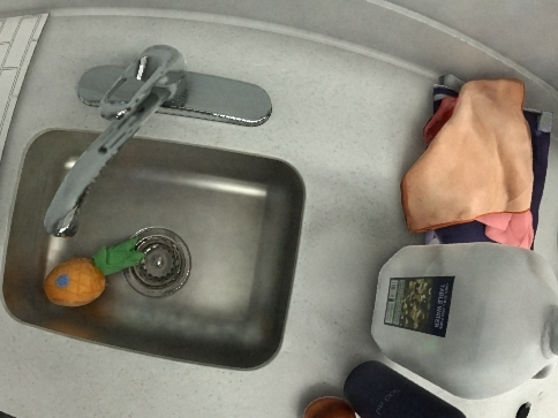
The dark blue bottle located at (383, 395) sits 32 cm from the camera.
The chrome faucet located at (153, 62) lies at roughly 30 cm from the camera.
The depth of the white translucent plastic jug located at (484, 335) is 23 cm.
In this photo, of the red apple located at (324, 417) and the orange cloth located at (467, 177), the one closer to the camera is the red apple.
